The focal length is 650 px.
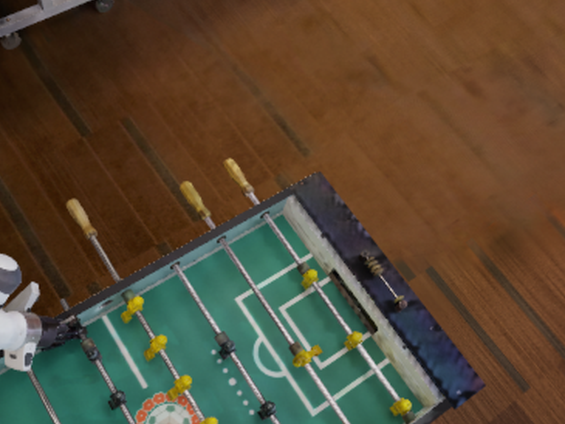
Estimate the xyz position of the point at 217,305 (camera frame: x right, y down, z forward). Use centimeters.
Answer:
(-18.2, 26.1, 181.2)

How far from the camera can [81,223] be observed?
175.7 centimetres

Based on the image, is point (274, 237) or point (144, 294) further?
point (274, 237)

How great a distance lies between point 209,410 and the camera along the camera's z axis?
1.688 metres

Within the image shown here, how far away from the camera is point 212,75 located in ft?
10.022

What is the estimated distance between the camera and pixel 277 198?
1863 mm

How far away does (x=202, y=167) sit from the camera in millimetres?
2835

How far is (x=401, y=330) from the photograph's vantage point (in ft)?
5.747

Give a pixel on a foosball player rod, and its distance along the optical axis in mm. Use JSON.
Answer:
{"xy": [311, 279], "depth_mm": 1784}

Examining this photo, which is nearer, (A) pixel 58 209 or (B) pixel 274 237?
(B) pixel 274 237

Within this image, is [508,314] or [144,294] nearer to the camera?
[144,294]

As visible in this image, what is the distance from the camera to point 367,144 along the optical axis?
9.944ft

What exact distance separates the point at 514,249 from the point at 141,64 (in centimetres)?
188.8

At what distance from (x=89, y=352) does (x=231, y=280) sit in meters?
0.447

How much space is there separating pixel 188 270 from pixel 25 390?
52.7cm

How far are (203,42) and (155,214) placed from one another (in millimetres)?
942

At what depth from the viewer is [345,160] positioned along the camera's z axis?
2.975 metres

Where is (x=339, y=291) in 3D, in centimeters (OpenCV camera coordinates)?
(16.4, 23.0, 189.1)
